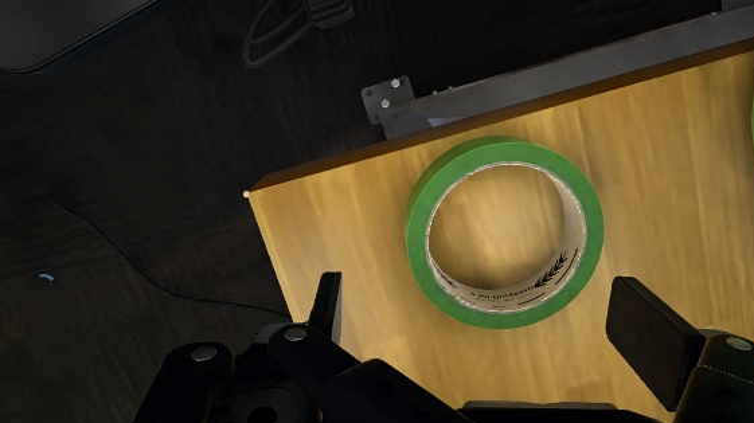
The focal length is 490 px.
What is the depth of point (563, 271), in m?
0.255
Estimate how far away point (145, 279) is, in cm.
103.8
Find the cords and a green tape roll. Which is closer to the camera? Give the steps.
Cords: at (257, 63), depth ≈ 30.9 cm
Green tape roll: at (567, 258), depth ≈ 25.7 cm
Compare the depths: 25.7 < 30.9
Closer to the camera: green tape roll
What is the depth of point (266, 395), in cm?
10.3
